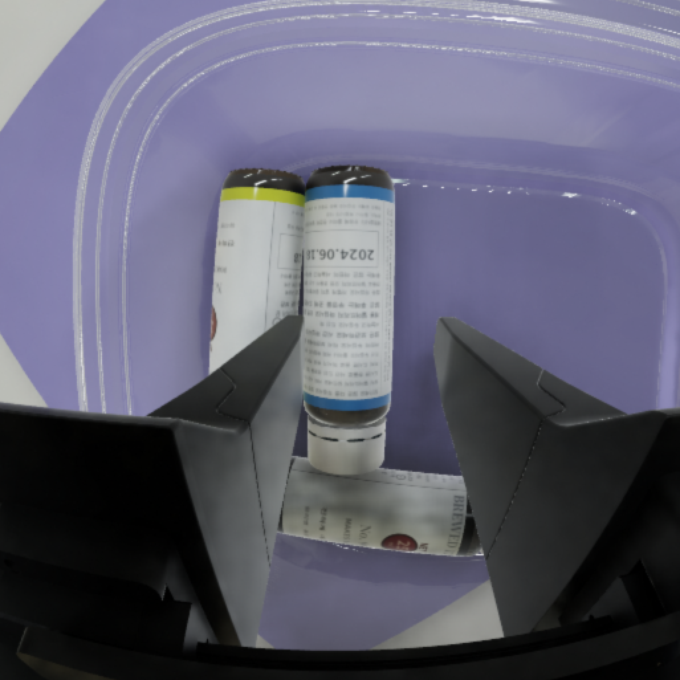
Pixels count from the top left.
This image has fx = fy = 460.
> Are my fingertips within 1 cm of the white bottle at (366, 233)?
Nope.
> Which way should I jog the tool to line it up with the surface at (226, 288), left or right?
Left.
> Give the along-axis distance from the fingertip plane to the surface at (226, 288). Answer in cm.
0.9 cm.
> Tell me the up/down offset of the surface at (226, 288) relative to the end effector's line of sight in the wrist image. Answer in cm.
0.9 cm up.
